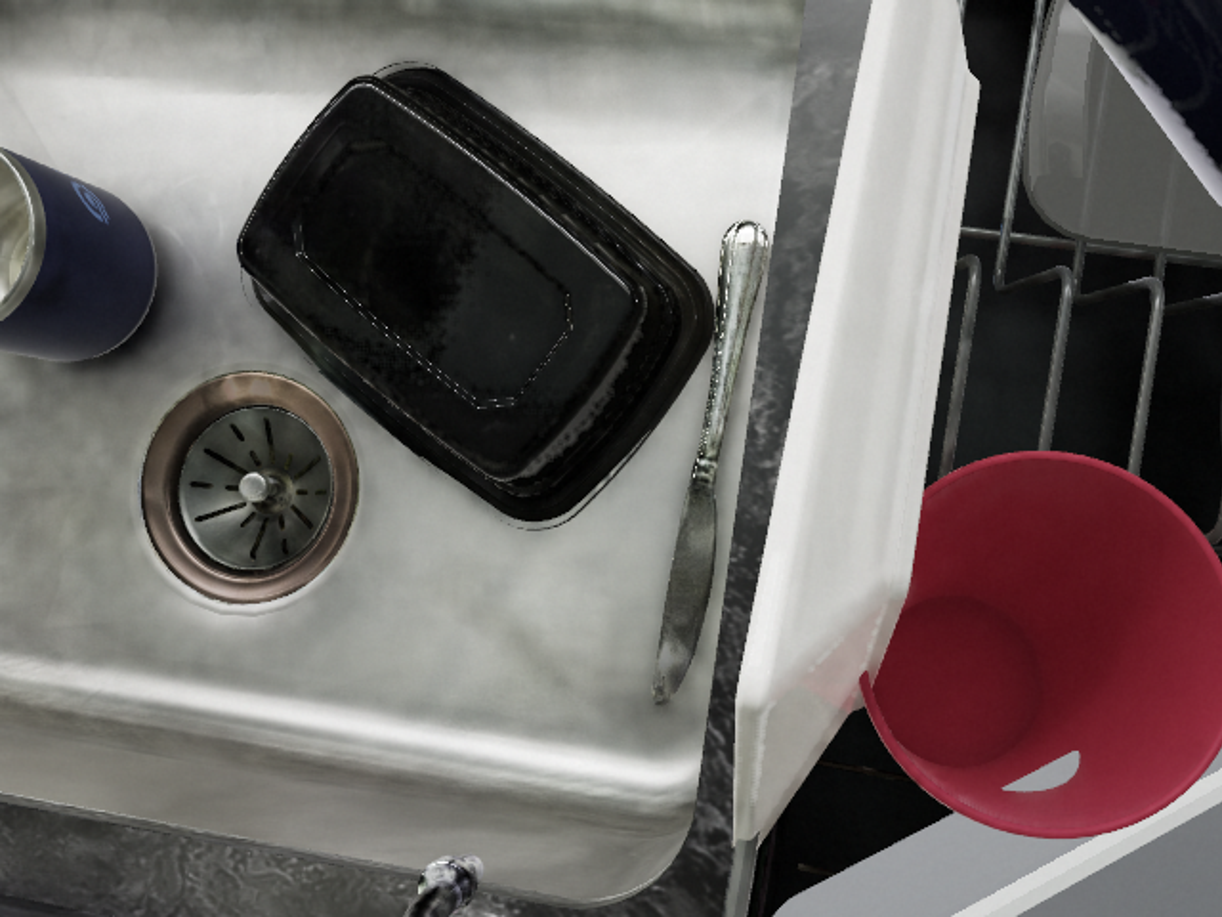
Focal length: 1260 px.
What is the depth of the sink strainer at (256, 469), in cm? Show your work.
Physical span: about 8.3 cm
Edge pixels: (256, 407), (256, 571)
Span in pixels = 571 - 407 = 164 px
Distance from the camera = focal length * physical span / span in pixels = 1260 * 8.3 / 164 = 63.8 cm
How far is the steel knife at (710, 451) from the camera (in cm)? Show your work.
Physical span: about 22.6 cm
Edge pixels: (669, 700), (749, 219)
Span in pixels = sqrt((749 - 669)^2 + (700 - 219)^2) = 488 px
Distance from the camera = focal length * physical span / span in pixels = 1260 * 22.6 / 488 = 58.4 cm
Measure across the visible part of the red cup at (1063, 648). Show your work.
Physical span: about 7.7 cm
Edge pixels: (1002, 830), (1124, 470)
Span in pixels = sqrt((1124 - 1002)^2 + (830 - 470)^2) = 380 px
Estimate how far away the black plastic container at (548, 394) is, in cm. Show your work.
Physical span: about 20.9 cm
Edge pixels: (292, 145), (648, 435)
Span in pixels = sqrt((648 - 292)^2 + (435 - 145)^2) = 459 px
Distance from the camera = focal length * physical span / span in pixels = 1260 * 20.9 / 459 = 57.4 cm
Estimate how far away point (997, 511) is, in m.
0.29
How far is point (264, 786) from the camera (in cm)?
55.5
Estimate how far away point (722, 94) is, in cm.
60.1
